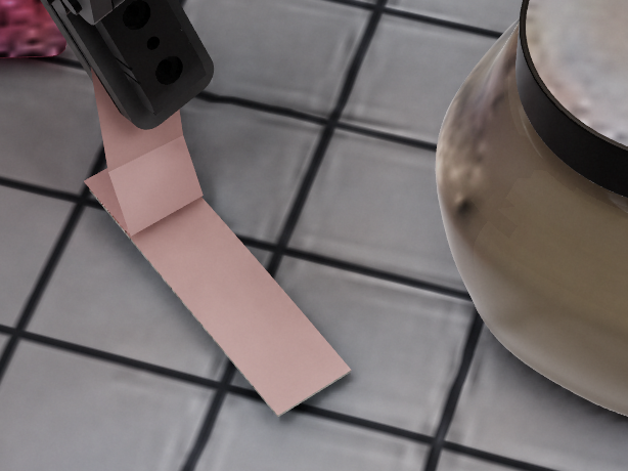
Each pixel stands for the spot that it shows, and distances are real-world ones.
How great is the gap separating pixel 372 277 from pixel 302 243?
0.018m

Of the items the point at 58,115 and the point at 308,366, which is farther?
the point at 58,115

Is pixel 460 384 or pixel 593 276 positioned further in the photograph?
pixel 460 384

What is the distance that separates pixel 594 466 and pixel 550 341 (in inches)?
1.28

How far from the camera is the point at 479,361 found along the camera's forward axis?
421 millimetres

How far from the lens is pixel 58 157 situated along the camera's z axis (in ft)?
1.500

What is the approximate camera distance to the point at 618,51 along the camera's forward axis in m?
0.359

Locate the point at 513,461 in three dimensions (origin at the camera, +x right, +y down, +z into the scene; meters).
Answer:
(0.041, 0.046, 0.407)

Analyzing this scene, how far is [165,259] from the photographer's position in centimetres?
43.3

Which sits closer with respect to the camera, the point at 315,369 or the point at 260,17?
the point at 315,369

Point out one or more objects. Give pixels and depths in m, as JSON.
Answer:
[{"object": "pink paper strip", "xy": [255, 302], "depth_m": 0.426}]

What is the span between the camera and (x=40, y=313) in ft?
1.415

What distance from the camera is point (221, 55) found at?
0.474m

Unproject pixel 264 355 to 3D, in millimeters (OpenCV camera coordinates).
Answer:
(-10, 25, 418)

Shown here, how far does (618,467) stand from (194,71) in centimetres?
12.0

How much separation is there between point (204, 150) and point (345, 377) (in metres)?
0.070

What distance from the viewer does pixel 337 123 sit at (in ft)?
1.513

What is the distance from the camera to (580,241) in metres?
0.370
